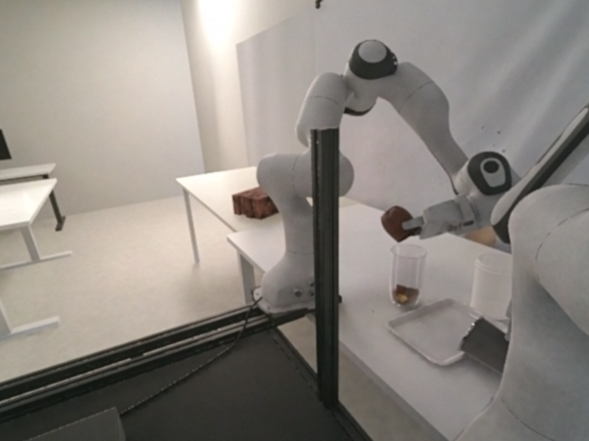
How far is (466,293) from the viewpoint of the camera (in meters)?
0.988

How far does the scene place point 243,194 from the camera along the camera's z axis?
1726mm

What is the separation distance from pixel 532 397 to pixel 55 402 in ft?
2.731

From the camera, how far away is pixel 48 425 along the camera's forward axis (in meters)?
0.612

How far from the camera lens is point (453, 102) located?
134.4 centimetres

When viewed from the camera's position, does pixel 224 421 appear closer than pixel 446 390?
Yes

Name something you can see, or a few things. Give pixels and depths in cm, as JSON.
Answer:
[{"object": "brown cup", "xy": [396, 213], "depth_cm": 88.3}, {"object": "clear container", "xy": [413, 268], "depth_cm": 87.5}]

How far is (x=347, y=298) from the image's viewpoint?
0.982m

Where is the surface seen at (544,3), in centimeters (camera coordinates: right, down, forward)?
(69.3, -60.3, 105.7)

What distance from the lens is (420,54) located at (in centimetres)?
143.3

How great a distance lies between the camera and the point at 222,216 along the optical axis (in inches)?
68.67

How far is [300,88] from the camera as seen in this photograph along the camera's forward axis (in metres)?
2.247

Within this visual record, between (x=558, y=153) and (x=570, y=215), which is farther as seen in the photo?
(x=558, y=153)

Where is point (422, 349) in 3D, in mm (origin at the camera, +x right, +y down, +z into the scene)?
(282, 290, 771)

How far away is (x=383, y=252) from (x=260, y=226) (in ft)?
1.929

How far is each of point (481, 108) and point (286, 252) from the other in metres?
0.882

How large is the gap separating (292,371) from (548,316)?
0.504 m

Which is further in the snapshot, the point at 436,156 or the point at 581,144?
the point at 436,156
